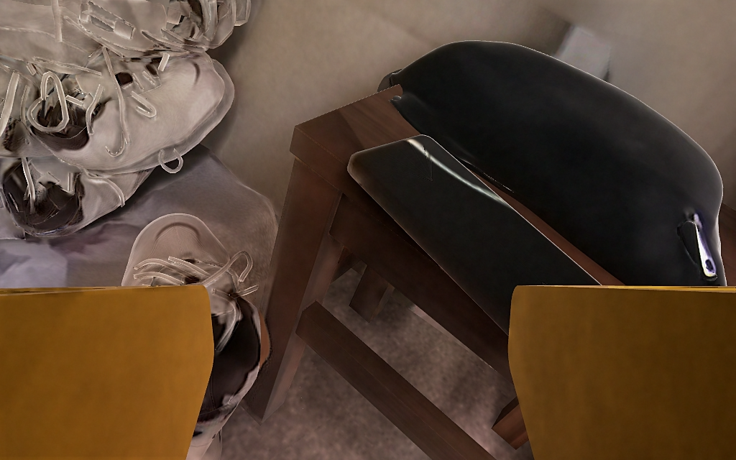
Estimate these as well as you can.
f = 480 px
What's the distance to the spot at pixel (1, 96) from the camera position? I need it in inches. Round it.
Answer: About 19in from the camera.
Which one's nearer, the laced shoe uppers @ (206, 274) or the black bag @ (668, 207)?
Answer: It's the black bag.
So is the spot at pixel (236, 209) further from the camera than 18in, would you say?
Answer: yep
